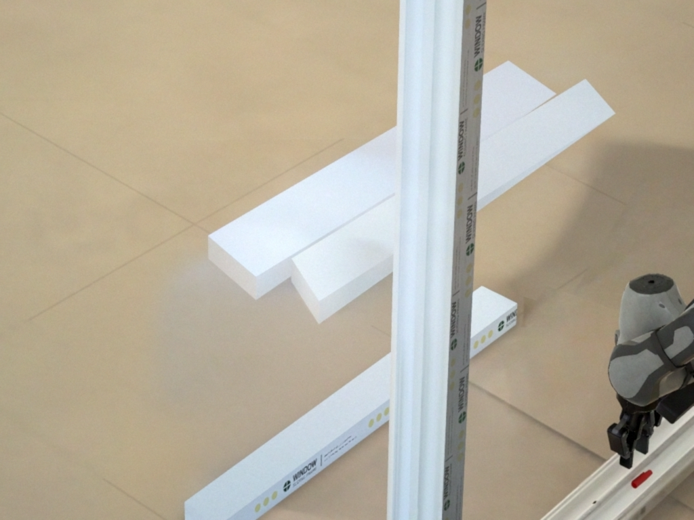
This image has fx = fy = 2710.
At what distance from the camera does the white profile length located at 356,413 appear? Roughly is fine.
roughly 4.4 m
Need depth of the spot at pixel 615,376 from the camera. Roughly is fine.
roughly 4.1 m
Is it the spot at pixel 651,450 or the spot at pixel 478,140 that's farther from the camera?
the spot at pixel 651,450
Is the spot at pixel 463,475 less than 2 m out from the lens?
nope
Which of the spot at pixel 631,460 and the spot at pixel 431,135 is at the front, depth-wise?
the spot at pixel 431,135
